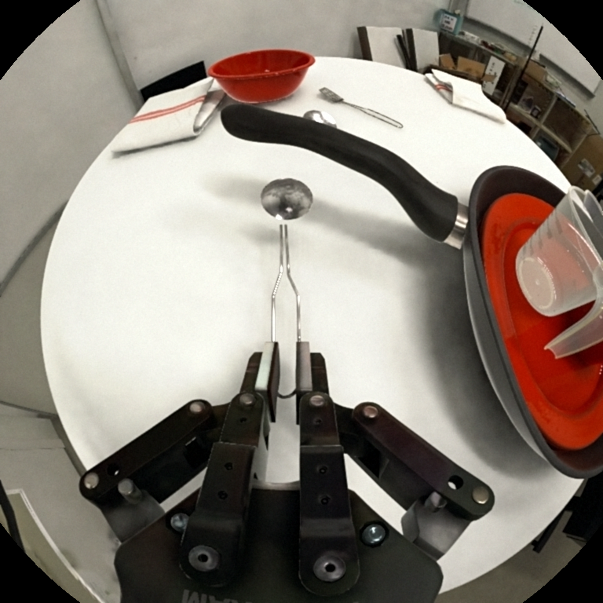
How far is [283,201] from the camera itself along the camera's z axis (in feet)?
0.55

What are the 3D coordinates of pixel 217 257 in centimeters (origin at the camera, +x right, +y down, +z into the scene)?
(-6.8, -3.6, 20.1)

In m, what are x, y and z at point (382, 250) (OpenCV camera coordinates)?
(0.067, -0.043, 0.204)

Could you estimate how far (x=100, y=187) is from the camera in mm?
249

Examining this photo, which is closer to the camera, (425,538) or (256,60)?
(425,538)

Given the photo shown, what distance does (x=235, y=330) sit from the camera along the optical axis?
178mm

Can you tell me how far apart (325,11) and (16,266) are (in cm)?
134.6

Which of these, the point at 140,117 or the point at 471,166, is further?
the point at 140,117

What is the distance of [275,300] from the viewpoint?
7.37 inches

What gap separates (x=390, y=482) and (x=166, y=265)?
217 mm

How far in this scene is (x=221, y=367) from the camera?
0.17m

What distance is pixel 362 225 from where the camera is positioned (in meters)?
0.21

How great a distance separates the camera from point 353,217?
0.22 meters

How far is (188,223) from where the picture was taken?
216 millimetres

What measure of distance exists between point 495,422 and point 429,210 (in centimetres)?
17.1

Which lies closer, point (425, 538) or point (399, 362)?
point (425, 538)

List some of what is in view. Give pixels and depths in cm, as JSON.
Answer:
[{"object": "black frying pan", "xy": [413, 193], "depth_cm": 14.5}, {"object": "clear jug", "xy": [555, 269], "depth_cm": 11.5}, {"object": "striped white napkin", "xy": [183, 114], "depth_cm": 27.4}, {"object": "red bowl", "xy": [269, 83], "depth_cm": 26.0}, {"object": "small steel ladle", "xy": [274, 202], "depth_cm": 16.6}]

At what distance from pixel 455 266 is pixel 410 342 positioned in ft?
0.29
